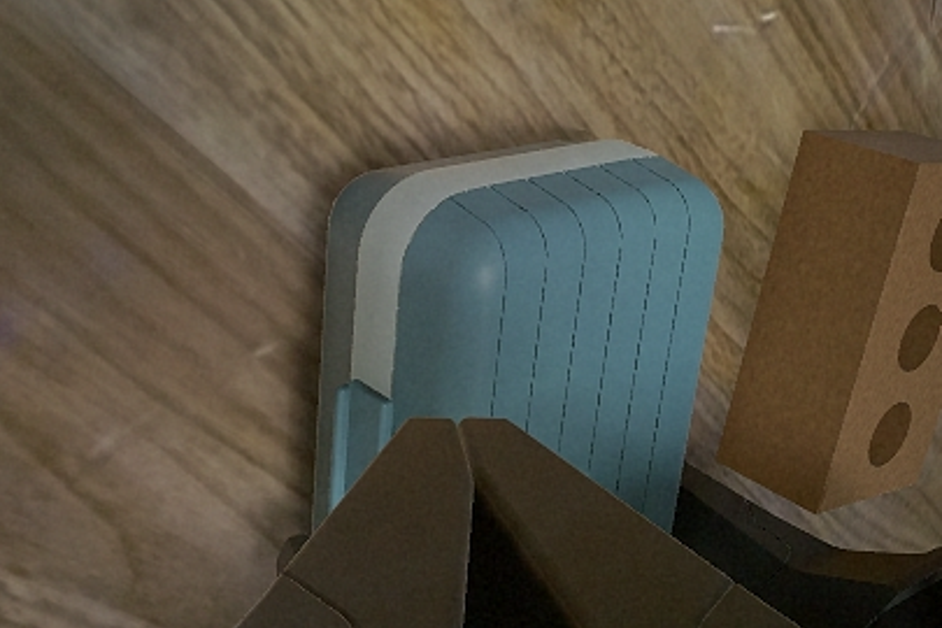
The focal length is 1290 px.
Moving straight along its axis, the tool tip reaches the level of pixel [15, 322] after one hundred seven millimetres.
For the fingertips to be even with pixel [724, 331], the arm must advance two hundred twenty-seven millimetres.
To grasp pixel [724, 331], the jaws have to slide right.
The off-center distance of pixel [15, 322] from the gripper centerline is sixty-five millimetres left.
